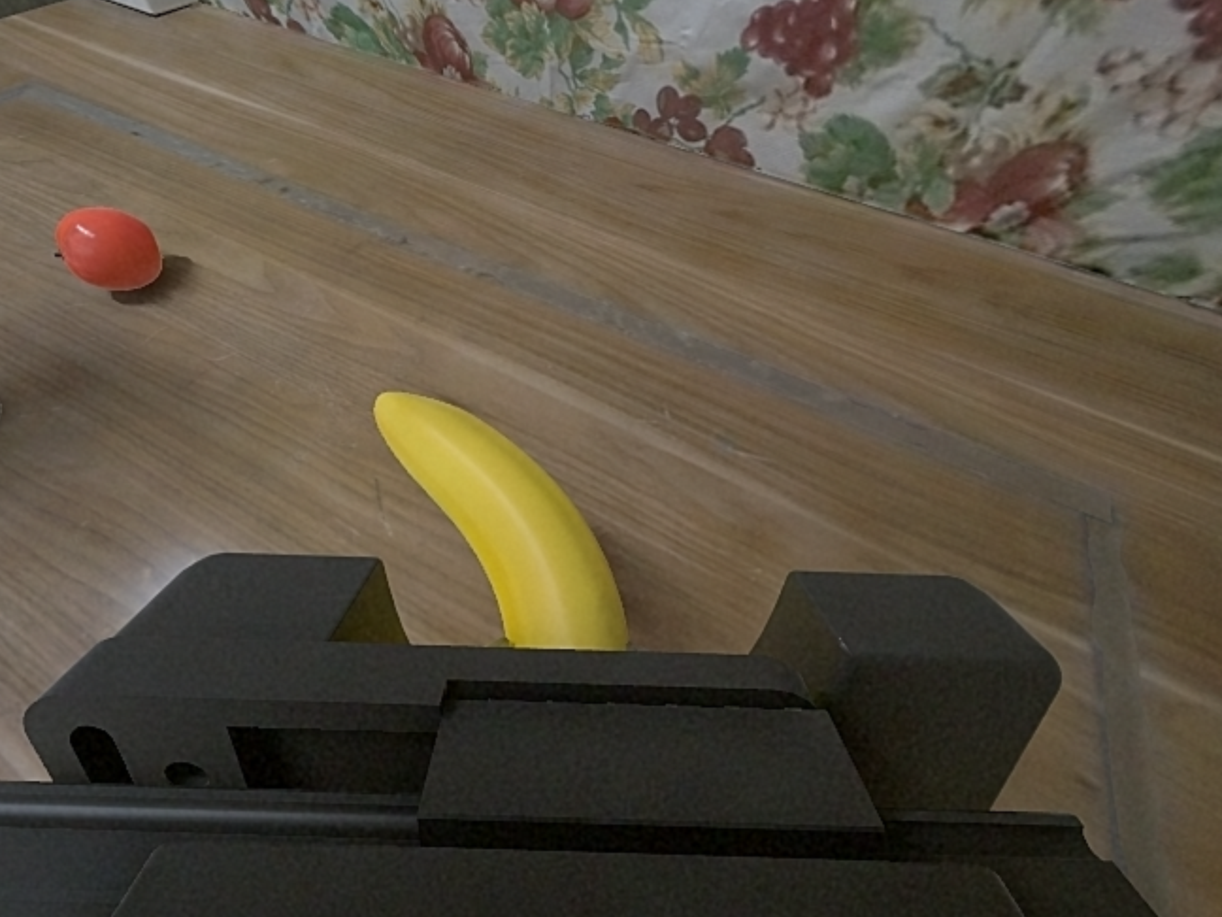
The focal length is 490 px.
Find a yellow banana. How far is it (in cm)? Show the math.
Location: (511, 521)
Edges: (468, 543), (559, 487)
Apparent size = sqrt((559 - 468)^2 + (543 - 487)^2) = 107 px
Real size: about 3.5 cm
Distance from the camera = focal length * real size / apparent size = 490 * 3.5 / 107 = 16.0 cm
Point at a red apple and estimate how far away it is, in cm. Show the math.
Location: (91, 255)
Edges: (107, 207), (107, 288)
Apparent size = 288 - 207 = 81 px
Real size: about 5.5 cm
Distance from the camera = focal length * real size / apparent size = 490 * 5.5 / 81 = 33.3 cm
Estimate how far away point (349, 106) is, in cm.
54.0
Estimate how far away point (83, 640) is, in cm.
23.4
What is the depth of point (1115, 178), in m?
0.385
